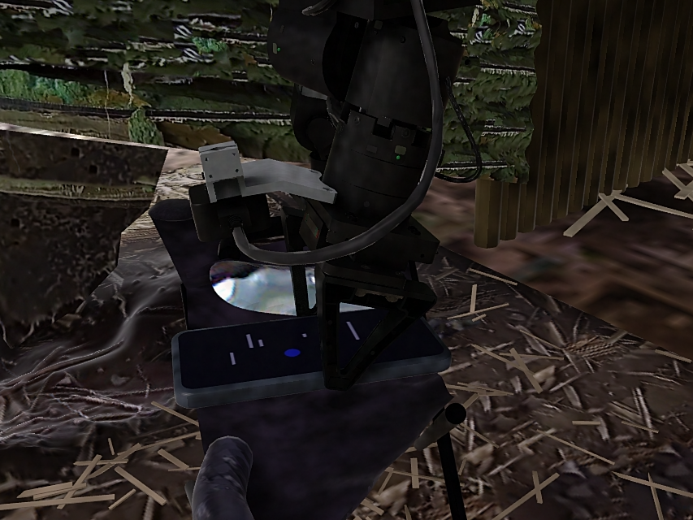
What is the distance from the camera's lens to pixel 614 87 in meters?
1.702

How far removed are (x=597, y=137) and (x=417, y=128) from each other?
1.453 metres

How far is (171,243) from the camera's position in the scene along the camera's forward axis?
77.2 cm

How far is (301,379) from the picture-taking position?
411 mm

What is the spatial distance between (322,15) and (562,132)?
1.333 m

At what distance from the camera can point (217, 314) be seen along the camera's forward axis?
683 mm

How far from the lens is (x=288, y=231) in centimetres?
46.5

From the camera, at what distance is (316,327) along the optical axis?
468 millimetres

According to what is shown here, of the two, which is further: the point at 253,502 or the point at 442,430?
the point at 442,430

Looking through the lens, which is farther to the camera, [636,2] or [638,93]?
[638,93]

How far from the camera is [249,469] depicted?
19.55 inches

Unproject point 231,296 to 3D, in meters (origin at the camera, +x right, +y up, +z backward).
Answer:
(-0.106, -0.034, -0.655)

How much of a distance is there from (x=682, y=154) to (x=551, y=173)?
0.625 metres

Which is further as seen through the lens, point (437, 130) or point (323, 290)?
point (323, 290)

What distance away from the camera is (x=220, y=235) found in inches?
15.67

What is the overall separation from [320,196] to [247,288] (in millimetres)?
286

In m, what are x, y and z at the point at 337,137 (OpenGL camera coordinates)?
(-0.005, 0.070, -0.404)

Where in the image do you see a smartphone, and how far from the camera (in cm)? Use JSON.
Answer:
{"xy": [236, 358], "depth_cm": 43.1}
